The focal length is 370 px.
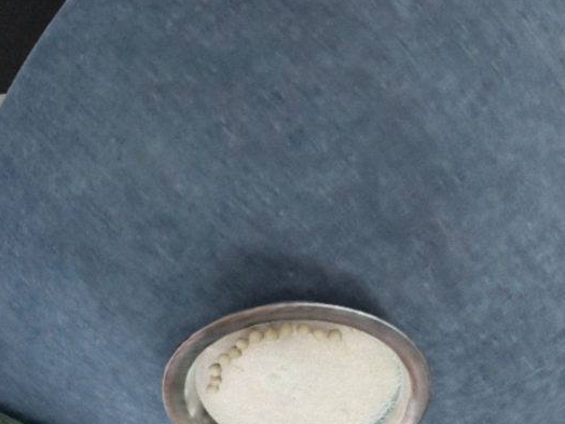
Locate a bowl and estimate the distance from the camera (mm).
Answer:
(193,354), 157 mm

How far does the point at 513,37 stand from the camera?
0.466ft

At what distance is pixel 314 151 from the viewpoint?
16.7 centimetres

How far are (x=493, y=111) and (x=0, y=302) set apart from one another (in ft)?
1.082

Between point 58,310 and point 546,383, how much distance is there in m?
0.350

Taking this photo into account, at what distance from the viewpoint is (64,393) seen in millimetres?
233

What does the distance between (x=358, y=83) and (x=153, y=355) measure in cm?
19.4

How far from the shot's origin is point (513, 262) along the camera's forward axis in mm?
179

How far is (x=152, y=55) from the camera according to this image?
15.6 cm

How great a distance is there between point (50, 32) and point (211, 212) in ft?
0.428

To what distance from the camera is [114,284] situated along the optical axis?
196 millimetres

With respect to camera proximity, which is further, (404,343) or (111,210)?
(111,210)

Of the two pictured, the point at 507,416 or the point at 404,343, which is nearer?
the point at 404,343

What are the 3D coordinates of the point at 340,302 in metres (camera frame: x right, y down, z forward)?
(0.030, 0.048, 0.191)

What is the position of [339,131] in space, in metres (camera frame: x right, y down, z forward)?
(0.025, -0.036, 0.163)

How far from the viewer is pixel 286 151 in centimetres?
16.8

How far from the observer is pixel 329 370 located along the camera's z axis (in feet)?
0.576

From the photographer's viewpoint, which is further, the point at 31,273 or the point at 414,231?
the point at 31,273
